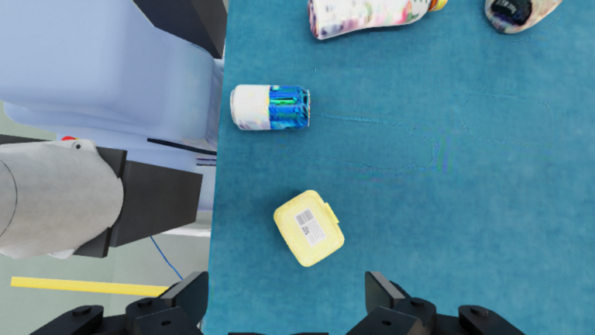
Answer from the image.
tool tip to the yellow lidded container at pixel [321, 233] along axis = 19.3 centimetres
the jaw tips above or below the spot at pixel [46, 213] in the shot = below
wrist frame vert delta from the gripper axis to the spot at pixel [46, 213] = 2.7 centimetres up
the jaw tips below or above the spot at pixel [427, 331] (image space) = above
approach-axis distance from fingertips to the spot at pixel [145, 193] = 31.4 centimetres
